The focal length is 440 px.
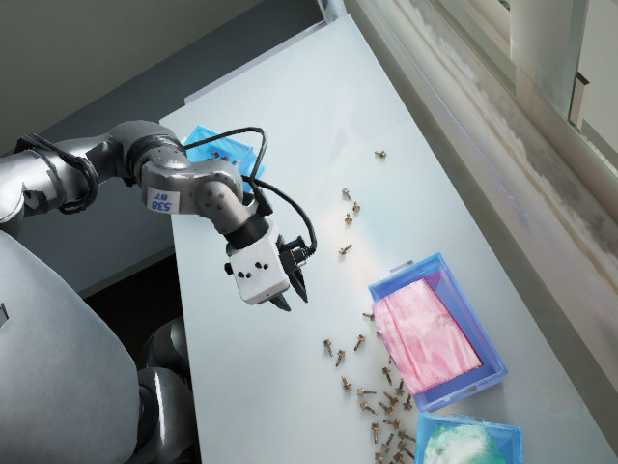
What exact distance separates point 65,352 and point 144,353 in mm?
329

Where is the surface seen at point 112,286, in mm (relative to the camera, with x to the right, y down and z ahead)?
(-799, 222, 1797)

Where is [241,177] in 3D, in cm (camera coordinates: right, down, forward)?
(-7.5, -6.1, 49.6)

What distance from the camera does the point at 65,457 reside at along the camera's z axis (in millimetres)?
397

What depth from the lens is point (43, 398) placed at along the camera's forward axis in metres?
0.368

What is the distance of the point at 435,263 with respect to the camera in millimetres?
505

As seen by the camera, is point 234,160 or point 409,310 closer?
point 409,310

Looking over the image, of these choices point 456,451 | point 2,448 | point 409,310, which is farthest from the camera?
point 409,310

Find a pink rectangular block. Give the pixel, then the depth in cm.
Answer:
(414, 314), 46.4 cm

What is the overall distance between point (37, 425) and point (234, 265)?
0.697ft

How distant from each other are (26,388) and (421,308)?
0.363 meters

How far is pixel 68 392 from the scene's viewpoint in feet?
1.306

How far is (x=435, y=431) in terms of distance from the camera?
16.45 inches

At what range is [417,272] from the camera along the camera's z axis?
1.669 ft

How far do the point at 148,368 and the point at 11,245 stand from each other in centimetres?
30.4

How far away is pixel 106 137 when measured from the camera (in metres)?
0.534

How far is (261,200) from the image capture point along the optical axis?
1.550 feet

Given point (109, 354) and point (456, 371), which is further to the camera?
point (109, 354)
